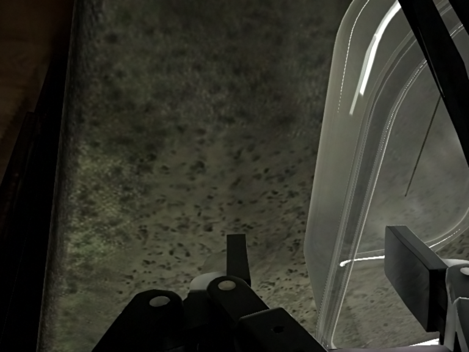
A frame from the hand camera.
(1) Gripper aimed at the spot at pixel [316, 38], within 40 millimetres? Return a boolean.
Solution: False
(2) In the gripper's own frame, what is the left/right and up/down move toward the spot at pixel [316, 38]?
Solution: Right by 1 millimetre / up by 80 millimetres
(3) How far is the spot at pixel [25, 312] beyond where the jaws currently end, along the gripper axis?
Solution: 281 millimetres
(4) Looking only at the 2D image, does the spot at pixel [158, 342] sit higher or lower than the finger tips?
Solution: Lower
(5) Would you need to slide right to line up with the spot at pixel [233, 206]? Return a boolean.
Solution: False
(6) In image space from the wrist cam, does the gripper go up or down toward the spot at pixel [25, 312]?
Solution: Down
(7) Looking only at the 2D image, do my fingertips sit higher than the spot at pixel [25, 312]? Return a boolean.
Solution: True
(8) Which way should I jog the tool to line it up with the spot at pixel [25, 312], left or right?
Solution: Left
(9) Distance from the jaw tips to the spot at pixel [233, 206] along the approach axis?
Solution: 47 millimetres
